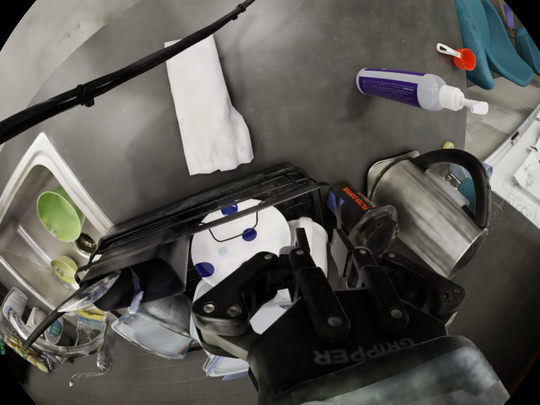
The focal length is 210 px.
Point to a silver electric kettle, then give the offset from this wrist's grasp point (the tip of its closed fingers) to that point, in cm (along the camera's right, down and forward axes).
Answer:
(436, 238), offset (22.4, 2.7, 9.6)

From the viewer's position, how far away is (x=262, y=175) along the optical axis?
291 mm

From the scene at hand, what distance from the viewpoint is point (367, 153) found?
36.8cm

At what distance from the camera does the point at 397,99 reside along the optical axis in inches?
8.92

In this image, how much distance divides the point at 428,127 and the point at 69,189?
2.409 feet

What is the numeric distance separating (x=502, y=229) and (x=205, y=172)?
2.302ft

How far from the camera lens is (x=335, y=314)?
6.7 cm

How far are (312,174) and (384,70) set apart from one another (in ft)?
0.692

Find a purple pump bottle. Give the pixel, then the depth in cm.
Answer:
[374,83], 24.9 cm

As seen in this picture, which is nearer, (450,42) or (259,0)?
(259,0)

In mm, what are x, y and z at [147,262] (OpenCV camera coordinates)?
(-179, 88, 268)

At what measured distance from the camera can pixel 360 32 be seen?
0.243m

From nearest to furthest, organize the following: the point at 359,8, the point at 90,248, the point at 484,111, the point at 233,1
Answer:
1. the point at 484,111
2. the point at 233,1
3. the point at 359,8
4. the point at 90,248

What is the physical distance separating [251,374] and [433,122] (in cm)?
55.2

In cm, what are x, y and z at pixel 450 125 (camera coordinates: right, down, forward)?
(46.5, -19.9, 38.3)

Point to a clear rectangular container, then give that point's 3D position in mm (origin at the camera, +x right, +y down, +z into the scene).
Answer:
(166, 337), at (-195, 253, 312)

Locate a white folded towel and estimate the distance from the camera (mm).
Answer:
(198,84), 235 mm

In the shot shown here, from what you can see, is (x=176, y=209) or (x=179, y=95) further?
(x=176, y=209)

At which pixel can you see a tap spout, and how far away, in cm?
(85, 348), 28.5 cm

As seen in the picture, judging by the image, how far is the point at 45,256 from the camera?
41.6 cm

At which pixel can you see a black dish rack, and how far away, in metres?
(292,201), 0.368 metres

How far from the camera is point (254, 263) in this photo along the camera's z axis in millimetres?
107

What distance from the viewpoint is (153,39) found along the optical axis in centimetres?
19.2
